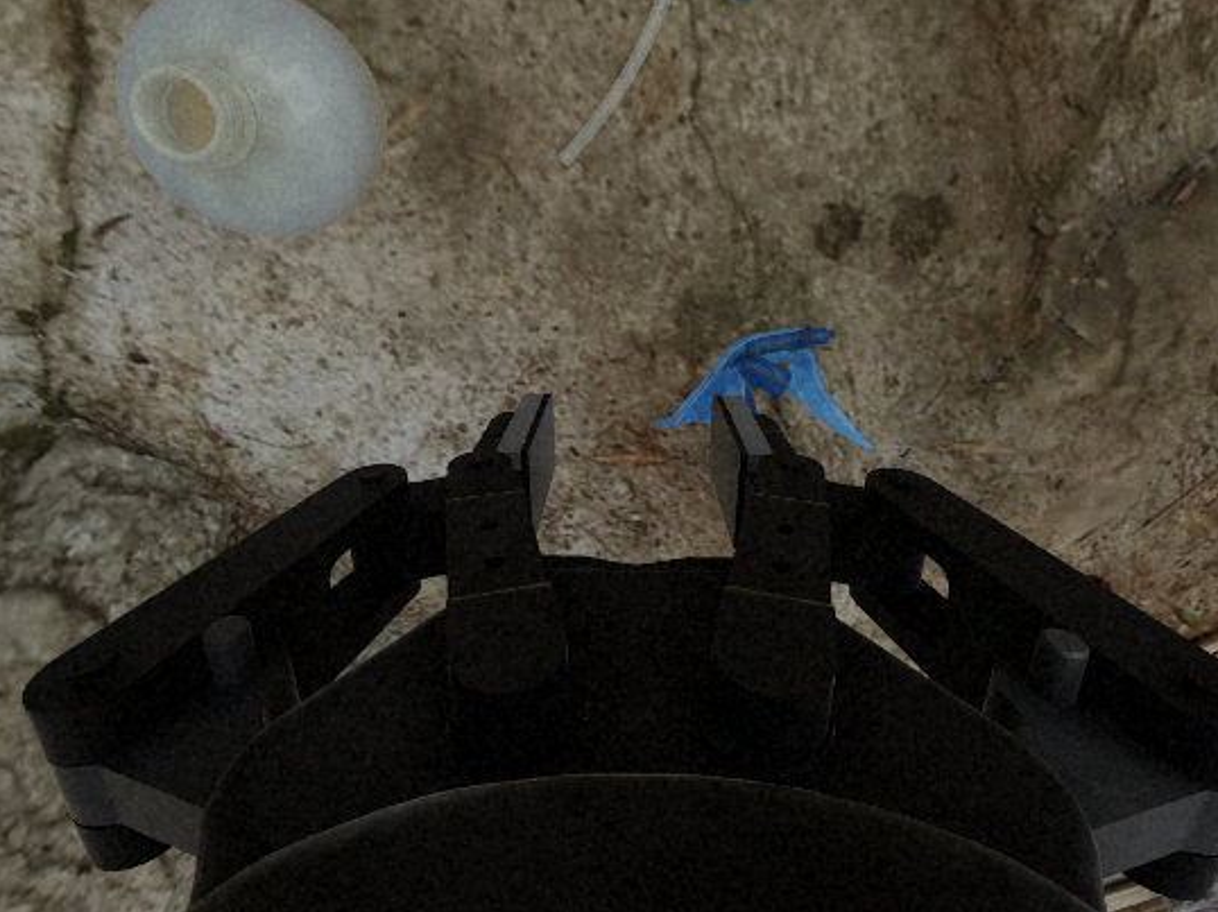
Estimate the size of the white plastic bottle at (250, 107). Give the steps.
Actual size ≈ 7.6 cm
Endpoints: (166, 192), (332, 26)
Size in the image = √((332 - 166)² + (192 - 26)²) = 235 px
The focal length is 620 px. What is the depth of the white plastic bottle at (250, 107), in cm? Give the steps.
Distance = focal length · actual size / size in the image = 620 · 7.6 / 235 = 20.1 cm
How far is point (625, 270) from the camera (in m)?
0.281
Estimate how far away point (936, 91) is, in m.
0.259
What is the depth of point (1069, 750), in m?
0.068
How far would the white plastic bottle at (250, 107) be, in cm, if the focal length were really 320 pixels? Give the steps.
Distance = focal length · actual size / size in the image = 320 · 7.6 / 235 = 10.3 cm
